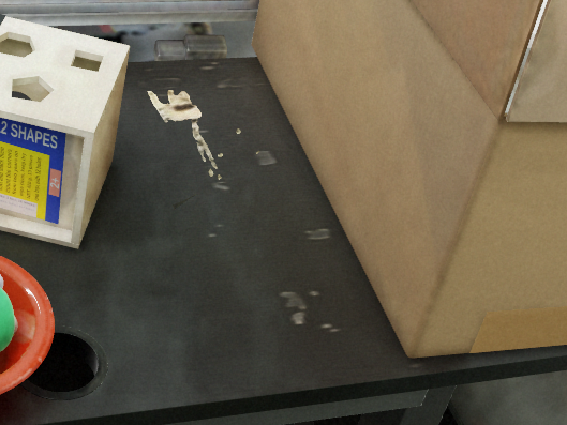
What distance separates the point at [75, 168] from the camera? 1.098 m
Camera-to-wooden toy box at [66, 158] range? 1.093 m
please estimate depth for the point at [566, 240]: 1.071 m
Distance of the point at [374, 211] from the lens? 1.167 m
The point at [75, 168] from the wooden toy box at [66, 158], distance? 0.012 m
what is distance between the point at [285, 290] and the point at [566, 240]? 0.257 m
